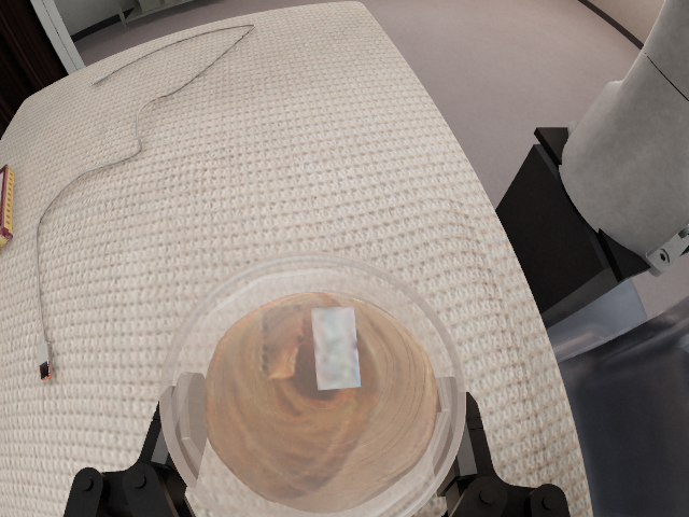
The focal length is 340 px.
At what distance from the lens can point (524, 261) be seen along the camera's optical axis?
1.135 ft

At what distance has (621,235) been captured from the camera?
0.723ft

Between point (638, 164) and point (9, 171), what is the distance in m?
0.660

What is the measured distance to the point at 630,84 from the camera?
16.9cm

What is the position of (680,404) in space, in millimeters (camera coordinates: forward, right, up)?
(164, 282, -122)

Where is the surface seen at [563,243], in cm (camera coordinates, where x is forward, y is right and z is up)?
(27.4, 20.7, 1.4)

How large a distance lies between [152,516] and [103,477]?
0.022 m

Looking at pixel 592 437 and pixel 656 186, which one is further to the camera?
pixel 592 437

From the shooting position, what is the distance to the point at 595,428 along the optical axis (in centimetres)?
27.6

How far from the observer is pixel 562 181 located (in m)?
0.260

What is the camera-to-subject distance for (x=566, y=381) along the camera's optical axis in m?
0.325

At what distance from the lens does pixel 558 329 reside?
55.5cm

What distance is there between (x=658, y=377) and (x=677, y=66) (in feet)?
0.818

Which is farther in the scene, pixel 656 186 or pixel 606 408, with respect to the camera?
pixel 606 408

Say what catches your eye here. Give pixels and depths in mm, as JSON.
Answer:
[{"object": "usb plug", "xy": [42, 352], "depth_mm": 183}]

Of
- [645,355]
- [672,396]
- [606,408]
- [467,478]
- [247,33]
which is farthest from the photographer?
[247,33]

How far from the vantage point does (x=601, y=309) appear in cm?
56.9

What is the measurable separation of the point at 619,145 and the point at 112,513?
35.3 cm
